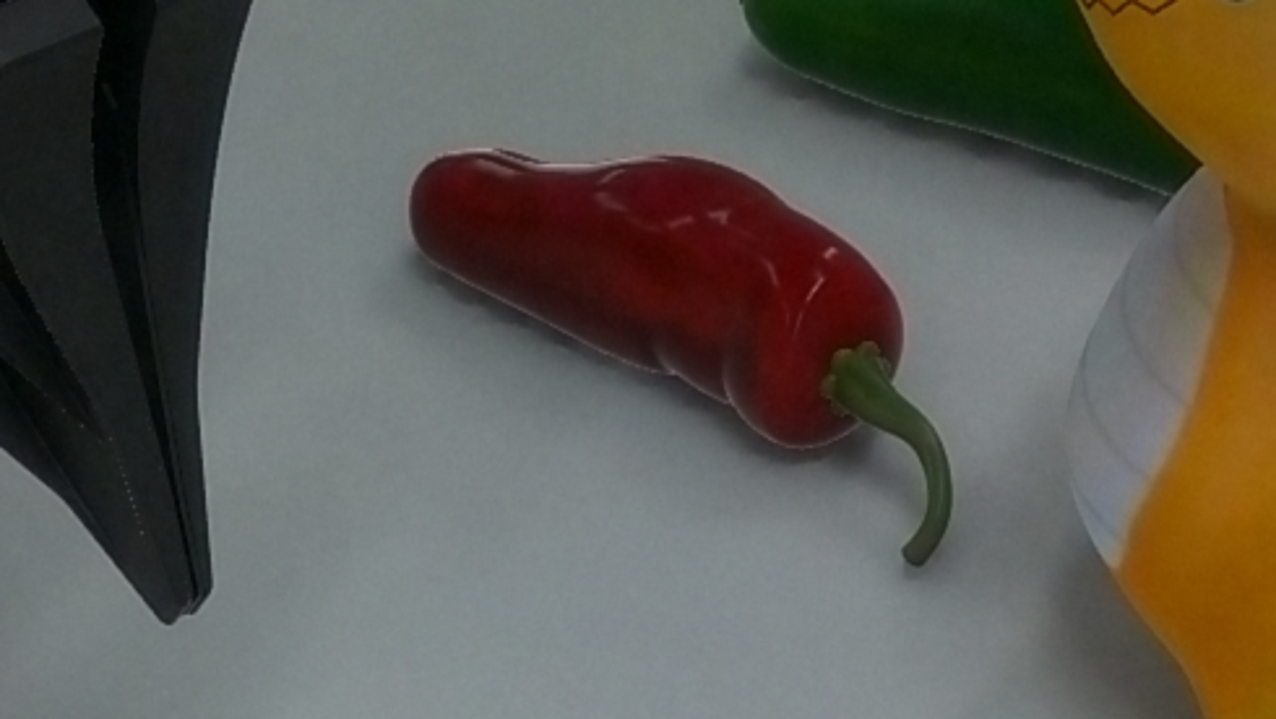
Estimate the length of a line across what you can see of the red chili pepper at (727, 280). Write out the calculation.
Actual size ≈ 4.7 cm
Edges: (668, 375), (780, 198)
Size in the image = √((780 - 668)² + (375 - 198)²) = 209 px
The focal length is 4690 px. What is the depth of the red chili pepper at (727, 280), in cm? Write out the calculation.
Distance from the camera = focal length × actual size / size in the image = 4690 × 4.7 / 209 = 105.5 cm
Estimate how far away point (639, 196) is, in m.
1.033
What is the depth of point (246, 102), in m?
1.167
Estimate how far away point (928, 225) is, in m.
1.102
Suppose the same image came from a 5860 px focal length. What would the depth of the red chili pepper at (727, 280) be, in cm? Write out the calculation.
Distance from the camera = focal length × actual size / size in the image = 5860 × 4.7 / 209 = 131.8 cm
